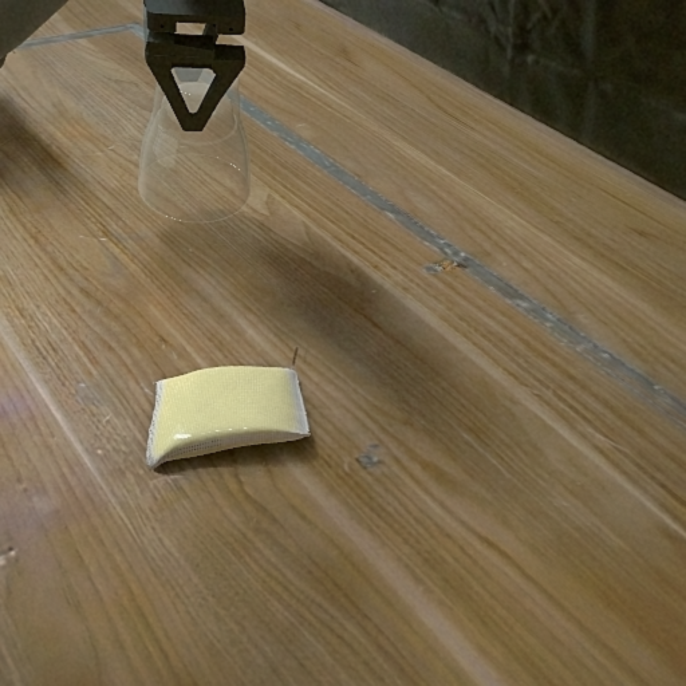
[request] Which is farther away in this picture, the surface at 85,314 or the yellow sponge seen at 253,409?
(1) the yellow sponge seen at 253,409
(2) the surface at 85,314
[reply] 2
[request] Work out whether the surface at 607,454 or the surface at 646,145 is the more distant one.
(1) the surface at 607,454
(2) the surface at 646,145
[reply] 2
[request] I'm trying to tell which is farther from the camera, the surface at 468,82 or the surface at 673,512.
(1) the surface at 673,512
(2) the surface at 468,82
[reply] 2
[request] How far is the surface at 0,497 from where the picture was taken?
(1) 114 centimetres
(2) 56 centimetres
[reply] 2
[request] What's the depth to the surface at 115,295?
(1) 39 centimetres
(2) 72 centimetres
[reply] 2
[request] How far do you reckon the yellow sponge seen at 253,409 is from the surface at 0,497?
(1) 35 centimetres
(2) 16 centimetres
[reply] 2
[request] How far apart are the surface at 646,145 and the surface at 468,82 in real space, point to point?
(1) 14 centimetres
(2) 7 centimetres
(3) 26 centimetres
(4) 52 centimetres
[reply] 3
